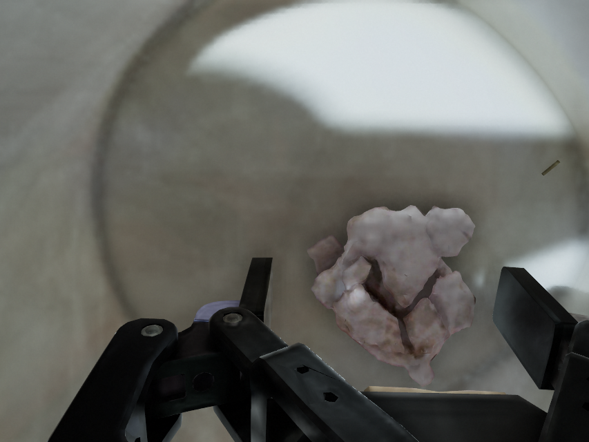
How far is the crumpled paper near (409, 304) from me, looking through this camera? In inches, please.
I'd estimate 6.0 inches.
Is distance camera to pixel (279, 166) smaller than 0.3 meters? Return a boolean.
true
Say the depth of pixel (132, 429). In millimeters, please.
86 millimeters, roughly.
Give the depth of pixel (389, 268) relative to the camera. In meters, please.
That's 0.148 meters.
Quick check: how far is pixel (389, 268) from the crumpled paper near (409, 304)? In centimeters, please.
About 1.4 centimeters, straight-line.
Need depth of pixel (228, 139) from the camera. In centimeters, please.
Approximately 15.8 centimeters.
